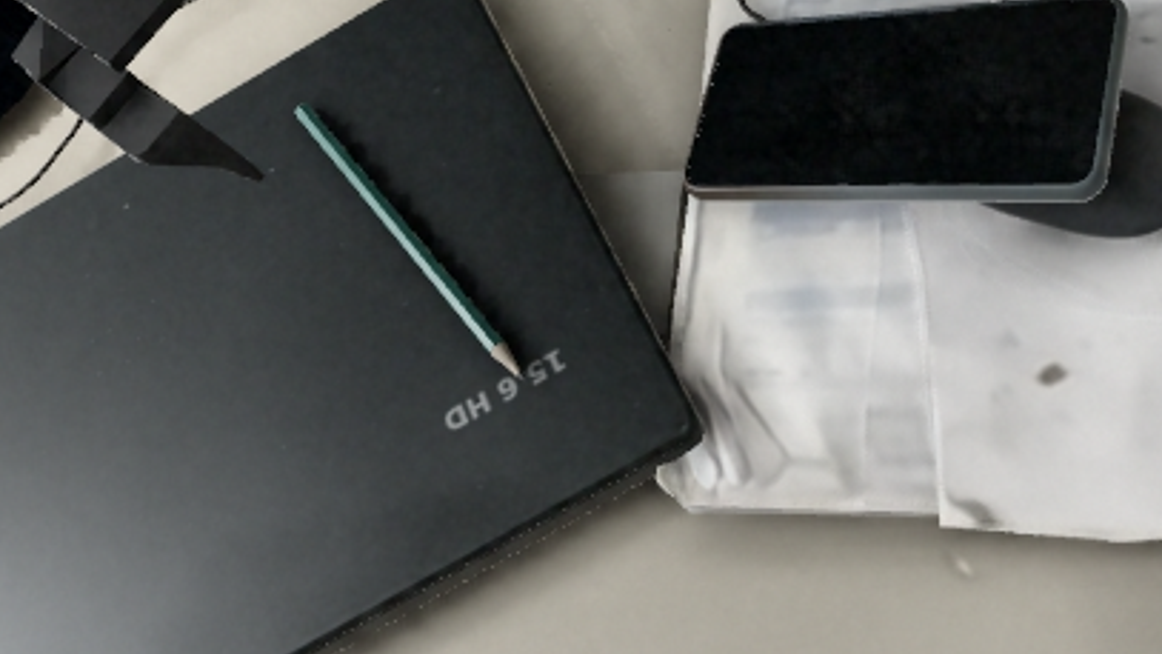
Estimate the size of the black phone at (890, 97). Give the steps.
Physical size ≈ 16.0 cm
Edges: (702, 97), (1118, 97)
Size in pixels = 1118 − 702 = 416 px
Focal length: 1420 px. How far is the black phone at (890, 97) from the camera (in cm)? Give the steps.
Distance = focal length × physical size ÷ size in pixels = 1420 × 16.0 ÷ 416 = 54.6 cm
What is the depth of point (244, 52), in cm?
68.6
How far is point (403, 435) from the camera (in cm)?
53.2
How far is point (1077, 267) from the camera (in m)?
0.490
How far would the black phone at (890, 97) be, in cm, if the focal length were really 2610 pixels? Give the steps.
Distance = focal length × physical size ÷ size in pixels = 2610 × 16.0 ÷ 416 = 100.4 cm
